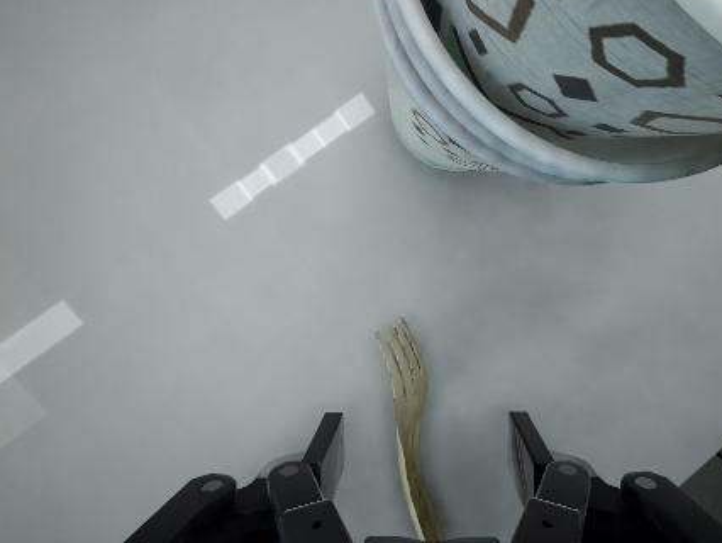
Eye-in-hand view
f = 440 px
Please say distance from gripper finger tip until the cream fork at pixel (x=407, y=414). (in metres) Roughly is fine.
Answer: Approx. 0.02m
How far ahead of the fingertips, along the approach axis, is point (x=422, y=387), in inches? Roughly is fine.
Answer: Approx. 1in
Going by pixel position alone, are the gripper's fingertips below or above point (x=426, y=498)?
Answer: Above
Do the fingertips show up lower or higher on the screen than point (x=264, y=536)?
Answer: Higher
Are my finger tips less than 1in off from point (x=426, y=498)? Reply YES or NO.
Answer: NO
